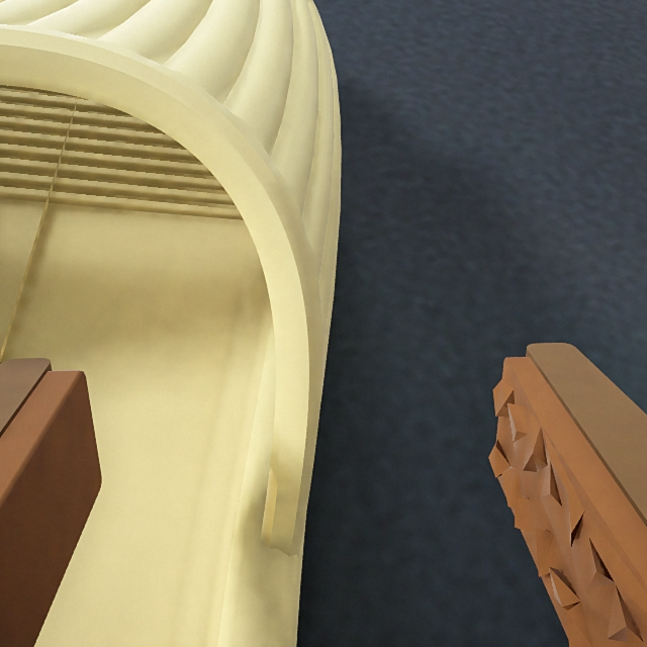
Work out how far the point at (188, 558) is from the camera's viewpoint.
9.3cm.
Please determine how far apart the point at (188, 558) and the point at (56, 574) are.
3.9cm.
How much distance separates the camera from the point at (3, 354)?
11.3cm.
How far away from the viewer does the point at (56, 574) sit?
5.6cm.
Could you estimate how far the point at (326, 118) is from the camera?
10.1cm.
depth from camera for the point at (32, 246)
12.6cm.
